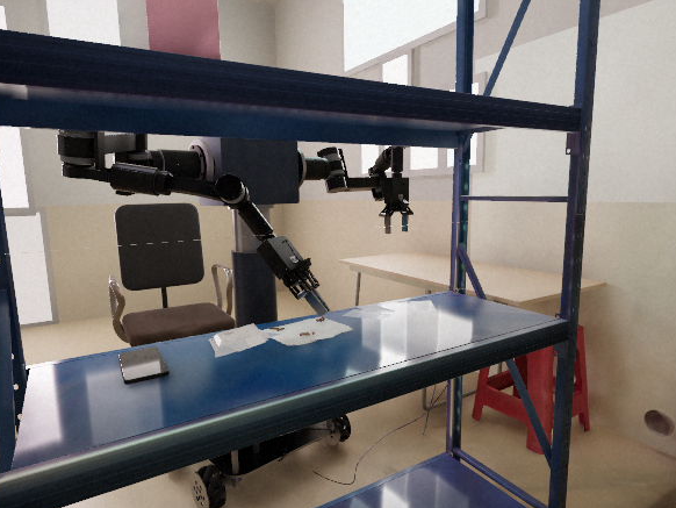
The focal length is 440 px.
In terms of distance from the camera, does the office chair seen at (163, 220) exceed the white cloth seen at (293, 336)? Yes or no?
Yes.
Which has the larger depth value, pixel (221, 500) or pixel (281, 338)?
Pixel (221, 500).
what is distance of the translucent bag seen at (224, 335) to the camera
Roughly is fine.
About 0.94 meters.
